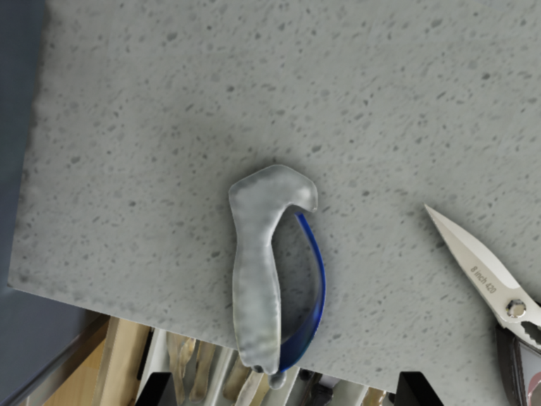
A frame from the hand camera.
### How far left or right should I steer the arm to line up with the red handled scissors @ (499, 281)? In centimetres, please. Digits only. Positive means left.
-13.9

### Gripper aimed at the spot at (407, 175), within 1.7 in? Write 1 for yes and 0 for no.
0

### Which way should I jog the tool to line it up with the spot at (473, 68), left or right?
right

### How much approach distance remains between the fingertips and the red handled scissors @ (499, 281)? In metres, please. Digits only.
0.050

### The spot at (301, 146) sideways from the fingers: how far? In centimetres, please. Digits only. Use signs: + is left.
-1.3

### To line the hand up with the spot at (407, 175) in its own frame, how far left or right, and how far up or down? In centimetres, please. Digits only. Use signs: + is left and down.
-8.0, -7.0

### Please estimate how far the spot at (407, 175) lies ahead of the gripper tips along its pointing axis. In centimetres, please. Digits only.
6.6

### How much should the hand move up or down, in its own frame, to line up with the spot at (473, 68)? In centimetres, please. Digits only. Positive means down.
-13.1

